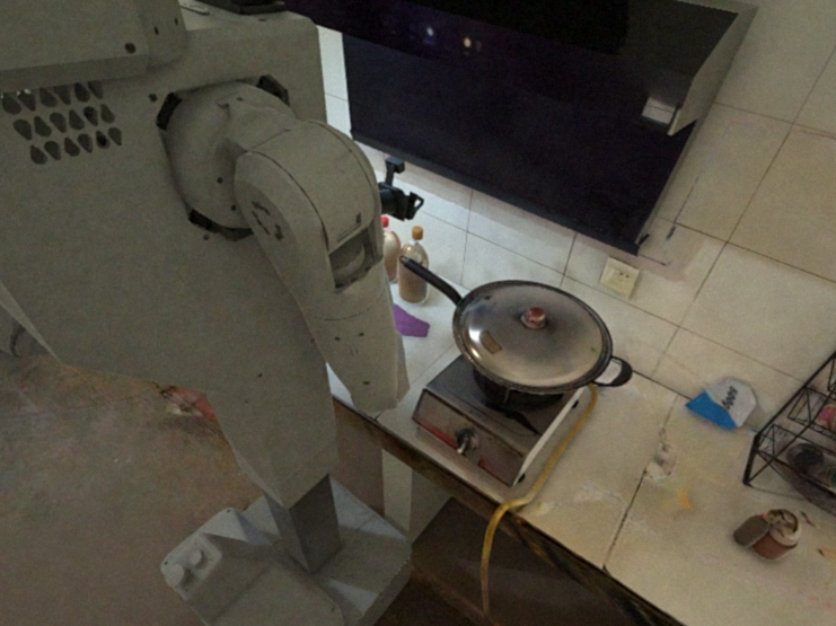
Edge to edge, how wide is the steel wok lid at (500, 337)? No need to be exact. -> Approx. 13 in
Estimate the distance that separates the steel gas stove at (465, 421) and the steel wok lid at (500, 337). No need to be exact. -> Approx. 8 in
